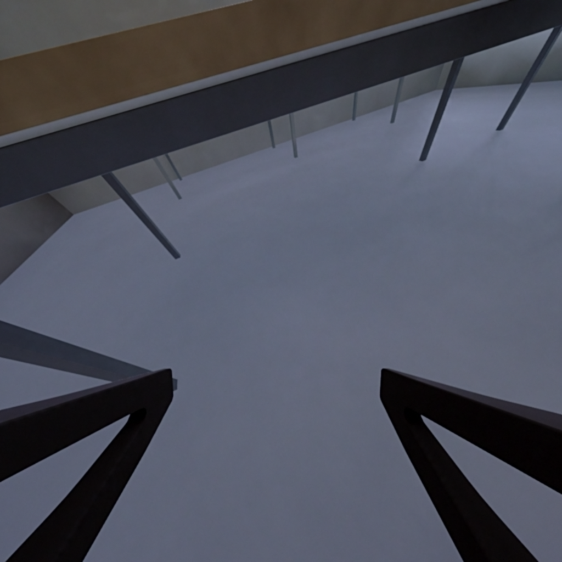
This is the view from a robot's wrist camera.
**Answer this for the image: point (43, 115) closer to the camera than point (385, 14)?
1: Yes
2: No**
1

**Answer this for the image: point (334, 6) closer to the camera than point (94, 523)?
1: No
2: Yes**
1

**Answer this for the image: point (454, 48) closer to the camera than point (185, 82)?
1: Yes
2: No**
2

